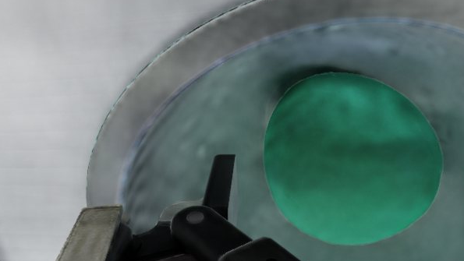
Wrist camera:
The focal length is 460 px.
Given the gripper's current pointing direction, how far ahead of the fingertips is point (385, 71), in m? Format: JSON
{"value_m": 0.028}

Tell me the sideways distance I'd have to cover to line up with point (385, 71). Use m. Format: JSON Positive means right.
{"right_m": 0.020}

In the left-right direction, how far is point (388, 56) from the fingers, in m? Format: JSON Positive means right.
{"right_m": 0.019}

